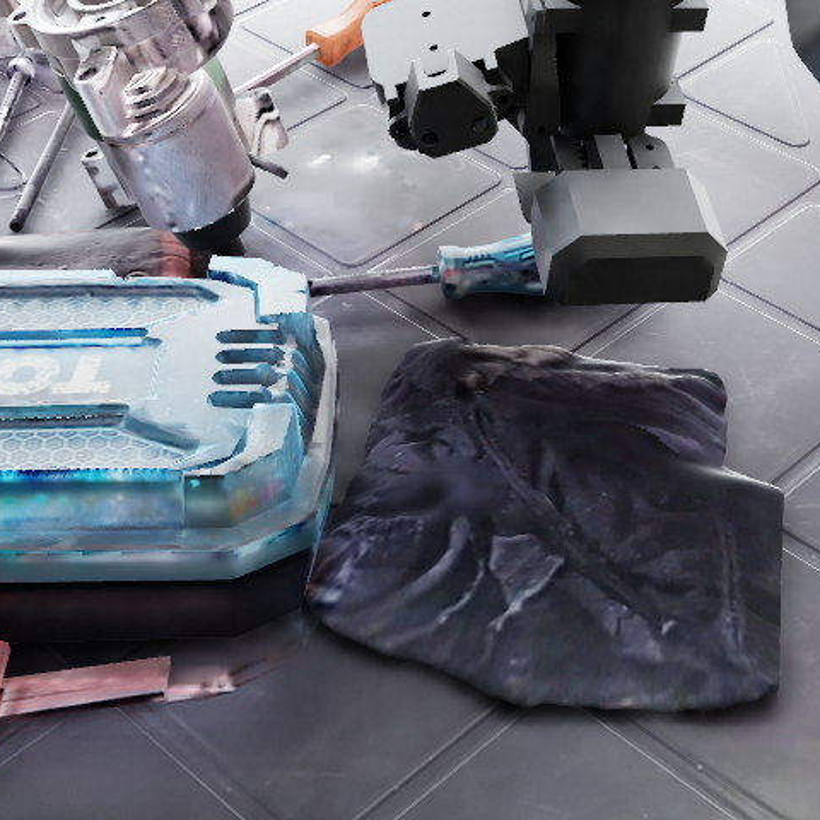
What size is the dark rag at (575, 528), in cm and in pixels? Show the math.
Real size ≈ 15.4 cm
Endpoints: (338, 506), (782, 549)
Size in pixels = sqrt((782 - 338)^2 + (549 - 506)^2) = 446 px
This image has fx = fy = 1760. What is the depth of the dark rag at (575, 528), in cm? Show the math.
Depth = focal length * real size / size in pixels = 1760 * 15.4 / 446 = 60.8 cm
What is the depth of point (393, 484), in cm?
61.7
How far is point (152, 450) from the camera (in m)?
0.55
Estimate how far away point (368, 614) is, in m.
0.58
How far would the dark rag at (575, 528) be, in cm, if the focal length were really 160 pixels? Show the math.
Depth = focal length * real size / size in pixels = 160 * 15.4 / 446 = 5.5 cm
